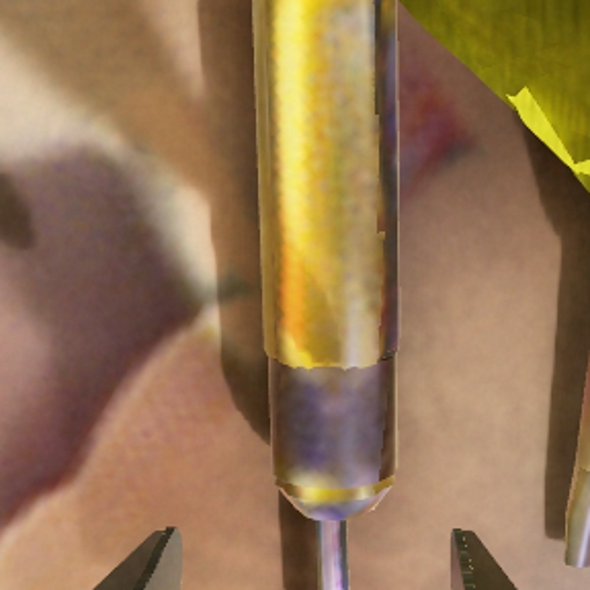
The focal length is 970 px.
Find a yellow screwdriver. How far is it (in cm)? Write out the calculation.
Position in the image: (336, 109)
Endpoints: (262, 295), (399, 293)
Size in pixels = sqrt((399 - 262)^2 + (295 - 293)^2) = 137 px
Physical size ≈ 1.8 cm
Distance = focal length * physical size / size in pixels = 970 * 1.8 / 137 = 12.7 cm
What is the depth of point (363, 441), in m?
0.130
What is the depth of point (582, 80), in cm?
11.6
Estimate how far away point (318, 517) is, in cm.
13.4
